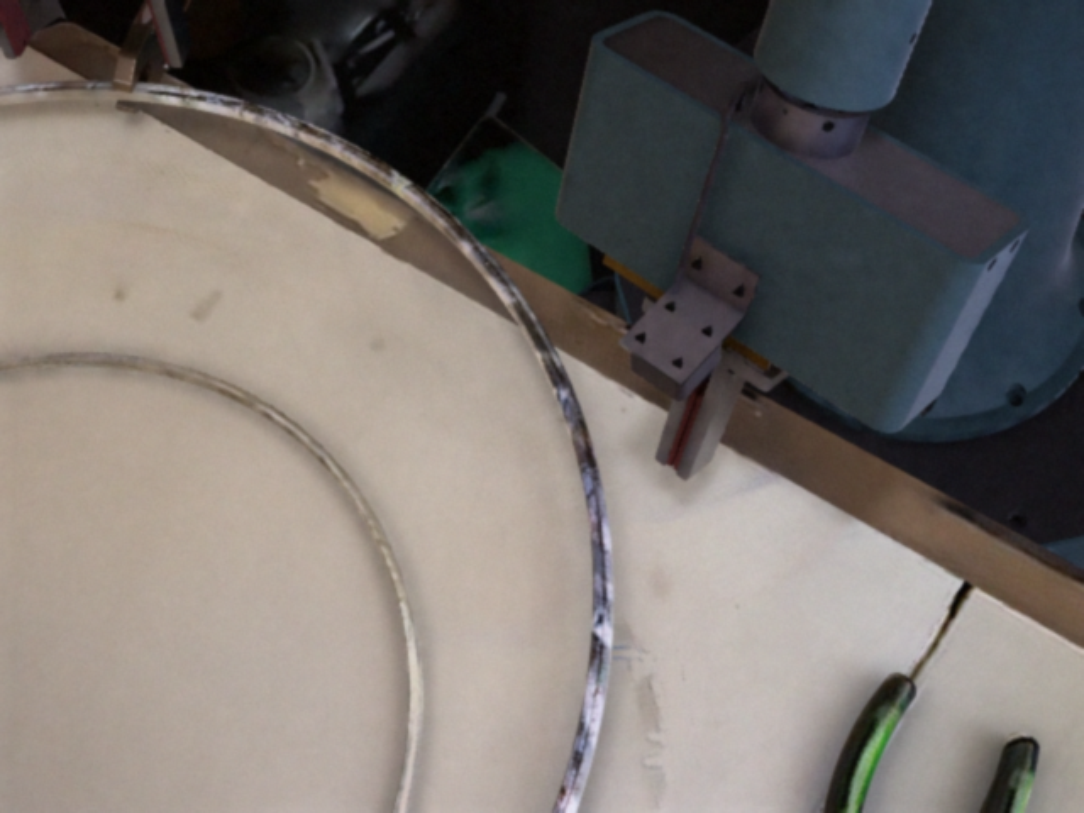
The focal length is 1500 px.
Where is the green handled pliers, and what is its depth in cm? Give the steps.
Location: (874, 722)
Opposite edges: (847, 736), (884, 753)
Apparent size = √((884 − 847)² + (753 − 736)²) = 41 px
Real size ≈ 1.5 cm
Distance from the camera = focal length × real size ÷ apparent size = 1500 × 1.5 ÷ 41 = 54.9 cm
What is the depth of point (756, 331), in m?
0.514
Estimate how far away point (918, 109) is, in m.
0.783
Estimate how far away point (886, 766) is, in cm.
56.7
